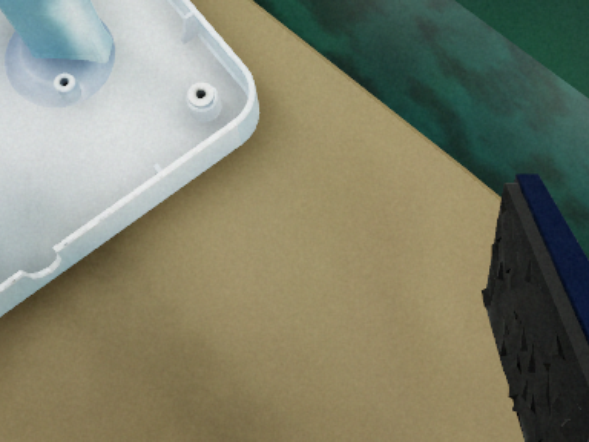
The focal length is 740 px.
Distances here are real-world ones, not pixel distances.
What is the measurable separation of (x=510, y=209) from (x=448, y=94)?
10.1cm

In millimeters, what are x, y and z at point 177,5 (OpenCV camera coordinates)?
(-33, -61, 208)

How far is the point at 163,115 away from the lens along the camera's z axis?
200 millimetres

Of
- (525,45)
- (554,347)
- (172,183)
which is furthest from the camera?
(525,45)

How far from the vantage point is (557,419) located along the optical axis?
9.1cm

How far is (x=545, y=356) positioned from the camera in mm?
95

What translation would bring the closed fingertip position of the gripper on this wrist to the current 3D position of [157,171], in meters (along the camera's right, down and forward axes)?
(-0.024, -0.016, 0.059)

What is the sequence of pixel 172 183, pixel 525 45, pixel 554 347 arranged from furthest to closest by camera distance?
1. pixel 525 45
2. pixel 172 183
3. pixel 554 347

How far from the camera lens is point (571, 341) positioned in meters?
0.087

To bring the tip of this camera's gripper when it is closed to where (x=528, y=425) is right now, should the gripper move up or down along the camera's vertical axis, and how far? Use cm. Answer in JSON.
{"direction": "down", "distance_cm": 2.5}

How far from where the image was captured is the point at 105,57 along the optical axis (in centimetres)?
20.2

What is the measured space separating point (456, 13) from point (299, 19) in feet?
0.151

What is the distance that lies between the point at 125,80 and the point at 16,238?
0.168 ft

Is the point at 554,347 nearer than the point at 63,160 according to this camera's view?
Yes

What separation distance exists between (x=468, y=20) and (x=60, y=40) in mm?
114

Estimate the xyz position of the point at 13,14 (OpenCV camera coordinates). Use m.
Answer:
(-0.069, -0.051, 0.183)

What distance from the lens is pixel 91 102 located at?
0.661 feet

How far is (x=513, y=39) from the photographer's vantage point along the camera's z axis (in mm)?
218

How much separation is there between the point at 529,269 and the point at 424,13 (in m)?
0.132

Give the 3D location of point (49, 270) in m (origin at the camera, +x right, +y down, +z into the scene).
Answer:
(-0.061, 0.012, 0.185)

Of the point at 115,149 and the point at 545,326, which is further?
the point at 115,149

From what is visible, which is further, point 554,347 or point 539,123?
point 539,123

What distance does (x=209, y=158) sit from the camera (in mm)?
193

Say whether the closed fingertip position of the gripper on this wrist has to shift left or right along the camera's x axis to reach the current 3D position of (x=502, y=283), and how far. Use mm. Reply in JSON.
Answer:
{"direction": "right", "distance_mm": 43}

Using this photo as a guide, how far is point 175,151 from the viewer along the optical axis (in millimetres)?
197

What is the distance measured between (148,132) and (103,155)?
1.3cm

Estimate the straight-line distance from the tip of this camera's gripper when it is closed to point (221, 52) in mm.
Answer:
89
